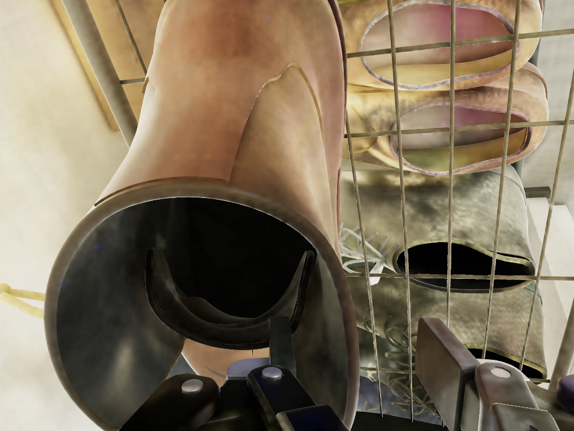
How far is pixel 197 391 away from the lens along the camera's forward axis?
0.106 m

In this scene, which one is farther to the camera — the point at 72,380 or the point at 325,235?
the point at 72,380

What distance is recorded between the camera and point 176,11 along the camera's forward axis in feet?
0.506

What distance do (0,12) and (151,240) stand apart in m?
0.452

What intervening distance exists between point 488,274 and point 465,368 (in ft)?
1.171

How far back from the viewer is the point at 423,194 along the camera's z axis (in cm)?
44.5

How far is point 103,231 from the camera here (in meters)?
0.119

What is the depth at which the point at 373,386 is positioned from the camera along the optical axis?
0.688 m

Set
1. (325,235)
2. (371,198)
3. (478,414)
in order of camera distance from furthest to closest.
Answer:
(371,198), (478,414), (325,235)

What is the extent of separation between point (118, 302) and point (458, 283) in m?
0.371

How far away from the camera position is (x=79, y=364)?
0.136 metres

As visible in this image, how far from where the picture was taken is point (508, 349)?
47.8 centimetres

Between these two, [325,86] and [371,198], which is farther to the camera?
[371,198]

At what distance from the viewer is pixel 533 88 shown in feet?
1.269

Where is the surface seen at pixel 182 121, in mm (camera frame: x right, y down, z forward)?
(-23, -21, 100)

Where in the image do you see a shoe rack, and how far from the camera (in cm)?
(393,51), 23.4 cm

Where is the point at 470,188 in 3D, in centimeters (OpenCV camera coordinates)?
(17.9, -2.6, 44.7)

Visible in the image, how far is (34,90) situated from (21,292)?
0.444 meters
